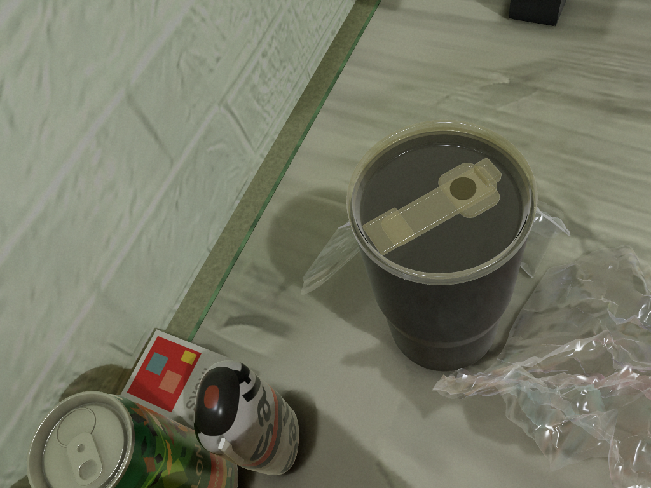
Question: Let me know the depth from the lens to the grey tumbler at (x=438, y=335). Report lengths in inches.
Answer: 12.0

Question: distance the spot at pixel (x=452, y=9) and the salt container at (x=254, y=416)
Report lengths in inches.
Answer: 16.8

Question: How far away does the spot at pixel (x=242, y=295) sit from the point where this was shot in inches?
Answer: 17.4

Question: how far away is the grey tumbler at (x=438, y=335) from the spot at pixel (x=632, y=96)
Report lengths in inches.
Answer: 11.5

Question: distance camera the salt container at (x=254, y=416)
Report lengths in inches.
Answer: 11.3

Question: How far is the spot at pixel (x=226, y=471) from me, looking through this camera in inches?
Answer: 13.8

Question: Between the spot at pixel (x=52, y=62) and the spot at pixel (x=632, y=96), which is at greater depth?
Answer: spot at pixel (x=632, y=96)

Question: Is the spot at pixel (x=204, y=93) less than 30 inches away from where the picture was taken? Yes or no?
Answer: yes

